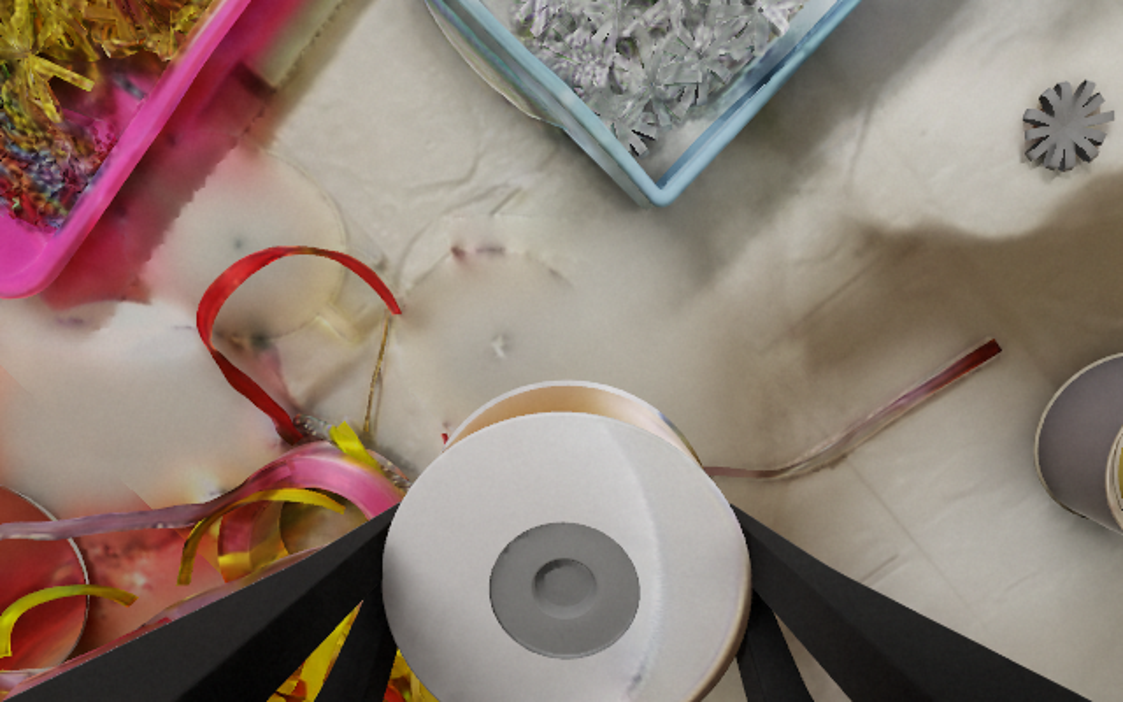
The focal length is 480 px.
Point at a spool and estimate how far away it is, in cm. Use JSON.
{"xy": [543, 527], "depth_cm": 8.9}
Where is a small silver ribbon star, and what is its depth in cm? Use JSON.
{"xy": [1065, 120], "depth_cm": 16.7}
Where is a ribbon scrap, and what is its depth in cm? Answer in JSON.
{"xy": [876, 423], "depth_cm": 18.7}
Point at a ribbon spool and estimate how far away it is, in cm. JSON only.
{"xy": [1064, 467], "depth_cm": 17.8}
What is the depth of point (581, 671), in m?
0.09
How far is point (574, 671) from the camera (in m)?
0.09
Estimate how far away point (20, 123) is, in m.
0.17
